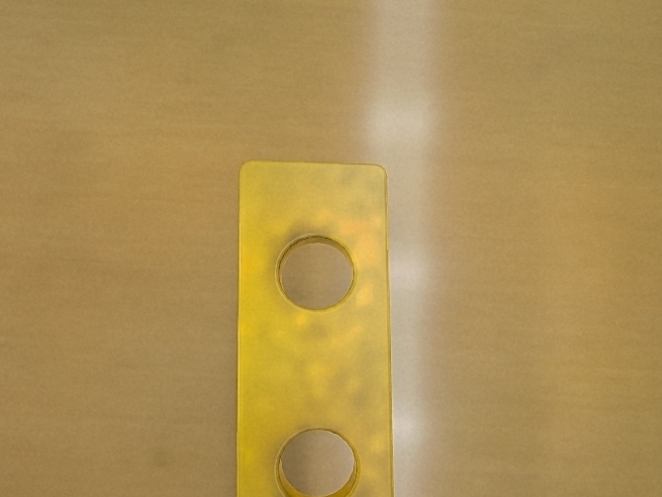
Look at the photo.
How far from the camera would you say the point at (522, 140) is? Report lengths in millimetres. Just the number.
190
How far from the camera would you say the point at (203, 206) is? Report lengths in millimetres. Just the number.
184
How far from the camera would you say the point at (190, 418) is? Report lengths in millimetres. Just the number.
172
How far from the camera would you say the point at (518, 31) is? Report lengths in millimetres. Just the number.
196
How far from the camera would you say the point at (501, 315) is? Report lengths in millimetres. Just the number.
180
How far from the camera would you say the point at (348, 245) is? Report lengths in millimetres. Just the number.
77
